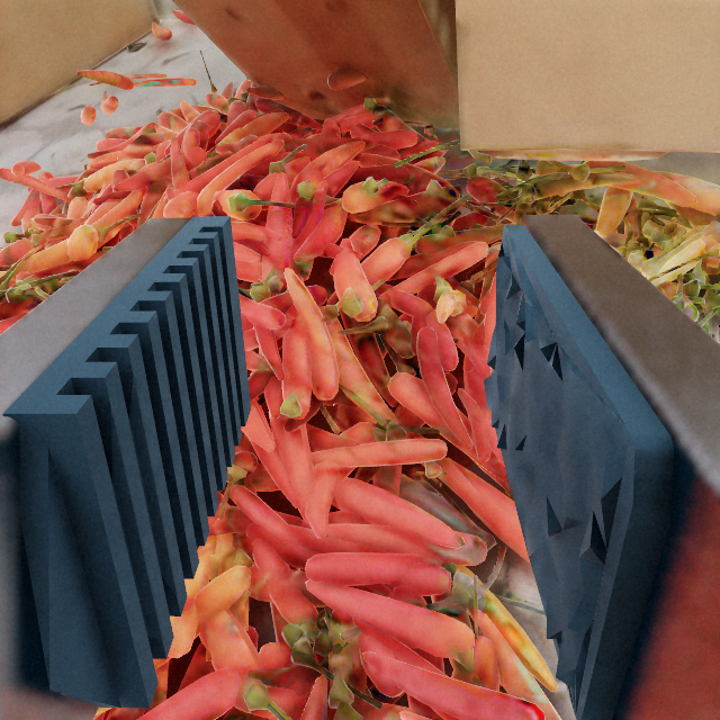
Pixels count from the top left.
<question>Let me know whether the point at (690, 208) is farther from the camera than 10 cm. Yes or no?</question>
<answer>Yes</answer>
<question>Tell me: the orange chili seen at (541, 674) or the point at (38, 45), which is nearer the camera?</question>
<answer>orange chili seen at (541, 674)</answer>
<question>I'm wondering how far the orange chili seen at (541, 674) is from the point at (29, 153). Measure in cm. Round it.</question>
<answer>52</answer>
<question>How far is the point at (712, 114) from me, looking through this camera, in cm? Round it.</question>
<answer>22</answer>
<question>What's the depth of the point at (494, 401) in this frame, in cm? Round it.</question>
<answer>7</answer>
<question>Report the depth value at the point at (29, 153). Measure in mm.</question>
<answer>519</answer>
